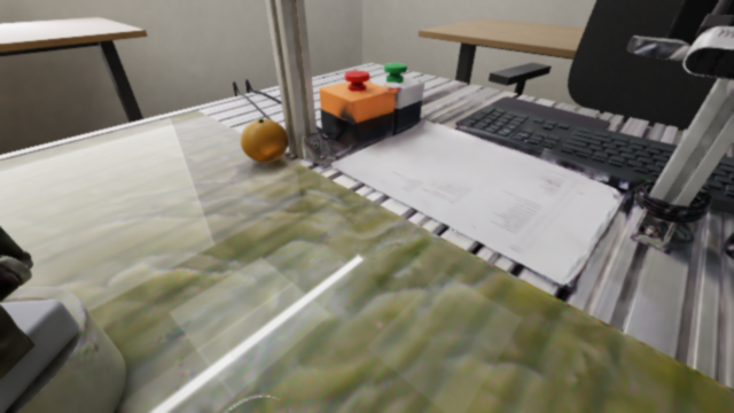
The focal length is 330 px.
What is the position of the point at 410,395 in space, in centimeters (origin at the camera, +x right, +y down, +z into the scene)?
(2.7, 11.8, 20.8)

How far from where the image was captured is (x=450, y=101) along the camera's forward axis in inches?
26.69

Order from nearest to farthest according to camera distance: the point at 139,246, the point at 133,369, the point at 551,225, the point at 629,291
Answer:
the point at 133,369, the point at 629,291, the point at 139,246, the point at 551,225

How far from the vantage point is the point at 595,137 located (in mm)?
484

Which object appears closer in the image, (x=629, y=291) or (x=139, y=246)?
(x=629, y=291)

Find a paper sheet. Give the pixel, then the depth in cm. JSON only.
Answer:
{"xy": [491, 178], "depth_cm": 41.7}

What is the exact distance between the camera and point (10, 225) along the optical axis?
341 millimetres

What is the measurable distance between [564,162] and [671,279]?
192mm

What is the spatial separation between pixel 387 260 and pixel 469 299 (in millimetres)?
78

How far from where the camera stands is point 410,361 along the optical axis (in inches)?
8.89

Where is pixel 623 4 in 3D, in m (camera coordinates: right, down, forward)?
(0.808, -0.638, 1.053)

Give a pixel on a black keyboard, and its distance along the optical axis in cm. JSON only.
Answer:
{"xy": [625, 169], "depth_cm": 41.5}

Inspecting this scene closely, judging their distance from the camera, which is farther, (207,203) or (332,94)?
(332,94)

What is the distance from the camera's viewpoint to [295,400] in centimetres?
20.5

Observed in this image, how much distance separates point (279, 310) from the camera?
0.26 m

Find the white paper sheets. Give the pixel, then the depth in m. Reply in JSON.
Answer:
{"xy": [588, 254], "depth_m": 0.311}

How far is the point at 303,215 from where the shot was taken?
0.36 metres

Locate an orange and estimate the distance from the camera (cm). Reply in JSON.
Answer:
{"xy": [257, 139], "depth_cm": 41.6}

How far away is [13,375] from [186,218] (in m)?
0.22

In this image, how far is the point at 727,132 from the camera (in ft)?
0.92

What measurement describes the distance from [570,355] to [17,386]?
30.8 cm
